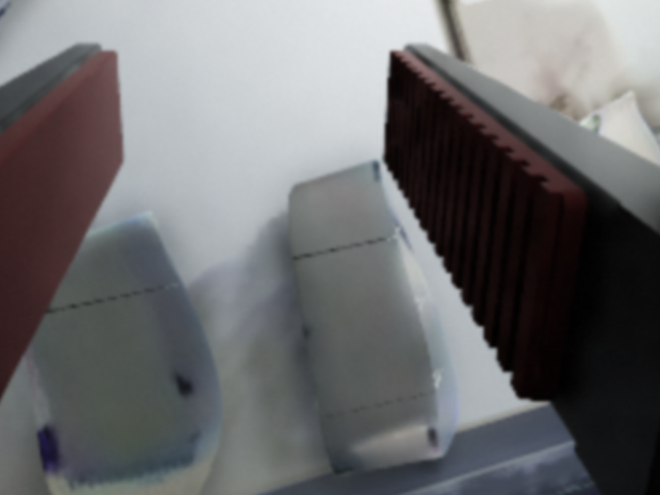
Tell me the distance from the viewpoint to the surface at x=150, y=450. Report lengths in m. Round it.
Answer: 0.21 m
Which sits closer to the camera, the surface at x=447, y=119 or the surface at x=263, y=127, in this frame?
Answer: the surface at x=447, y=119
I want the one farther from the camera, the surface at x=279, y=223 or the surface at x=431, y=89.
Answer: the surface at x=279, y=223
Find the distance between the surface at x=68, y=493 and the camera. Report lengths in m. Round it.
Answer: 0.20 m
How far apart are the surface at x=68, y=493 and the surface at x=431, y=89 in real space, point to point, in m? Round it.
Answer: 0.17 m
